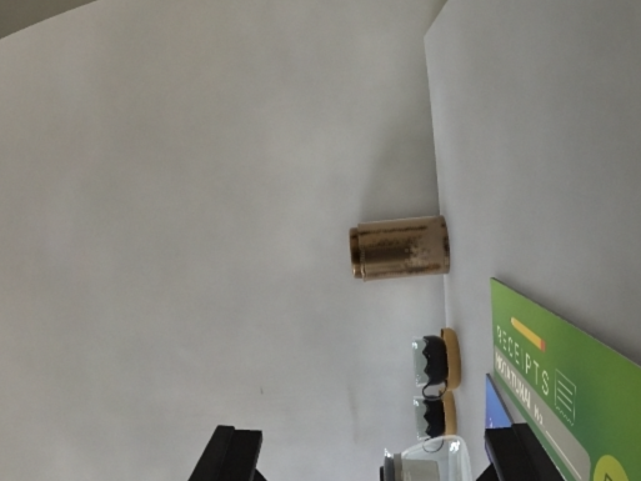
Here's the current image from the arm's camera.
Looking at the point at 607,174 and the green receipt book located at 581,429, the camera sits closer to the point at 607,174.
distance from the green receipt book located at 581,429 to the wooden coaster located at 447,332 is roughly 45.9cm
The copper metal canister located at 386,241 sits 67.9cm from the camera.
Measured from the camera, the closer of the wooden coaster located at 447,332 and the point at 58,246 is the wooden coaster located at 447,332.
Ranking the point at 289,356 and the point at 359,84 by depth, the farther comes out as the point at 289,356.
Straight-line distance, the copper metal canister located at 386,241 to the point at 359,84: 24.5cm.
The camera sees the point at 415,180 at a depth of 74.1cm.
